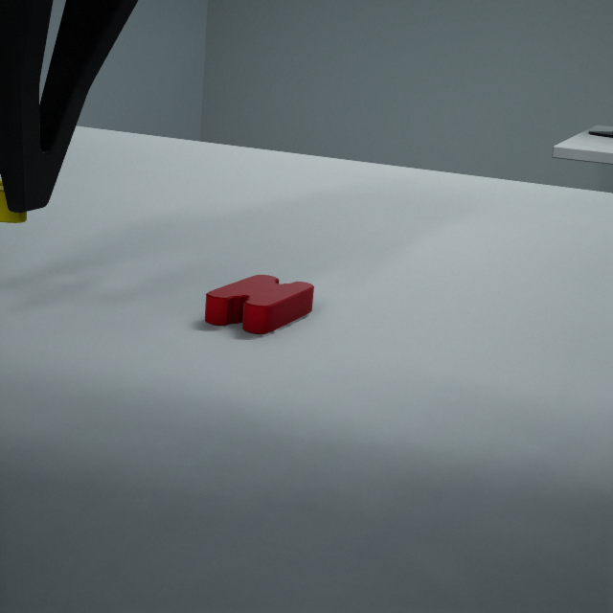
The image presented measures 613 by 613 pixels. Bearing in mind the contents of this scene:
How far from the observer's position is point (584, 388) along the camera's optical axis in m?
0.222

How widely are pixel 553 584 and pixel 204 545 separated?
0.171 ft

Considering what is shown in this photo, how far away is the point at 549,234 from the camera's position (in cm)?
44.4

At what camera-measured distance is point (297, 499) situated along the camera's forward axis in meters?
0.153

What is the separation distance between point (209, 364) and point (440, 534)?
0.284 ft

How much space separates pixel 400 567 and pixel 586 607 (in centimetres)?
2.7

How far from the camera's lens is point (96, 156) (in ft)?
1.958

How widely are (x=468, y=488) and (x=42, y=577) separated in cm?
7.6

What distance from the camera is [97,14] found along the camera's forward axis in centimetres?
22.8

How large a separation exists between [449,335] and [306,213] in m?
0.200

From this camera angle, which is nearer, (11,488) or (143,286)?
(11,488)

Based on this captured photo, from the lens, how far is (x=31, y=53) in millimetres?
199

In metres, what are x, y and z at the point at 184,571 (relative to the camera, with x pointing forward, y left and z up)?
(0.129, 0.017, -0.038)

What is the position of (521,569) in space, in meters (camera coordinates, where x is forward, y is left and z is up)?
(0.137, -0.032, -0.040)

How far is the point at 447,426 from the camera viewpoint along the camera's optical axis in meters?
0.190

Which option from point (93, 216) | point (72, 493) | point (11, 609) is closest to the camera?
point (11, 609)

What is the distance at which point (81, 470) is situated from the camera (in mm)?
157

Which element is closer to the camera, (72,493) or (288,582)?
(288,582)

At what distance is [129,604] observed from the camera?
12.0 cm

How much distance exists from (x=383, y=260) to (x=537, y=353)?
11.3 cm

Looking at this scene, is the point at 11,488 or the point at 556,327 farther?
the point at 556,327

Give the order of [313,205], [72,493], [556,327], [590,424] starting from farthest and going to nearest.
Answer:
1. [313,205]
2. [556,327]
3. [590,424]
4. [72,493]

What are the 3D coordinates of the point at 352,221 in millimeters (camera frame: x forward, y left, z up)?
(431, -22, 40)
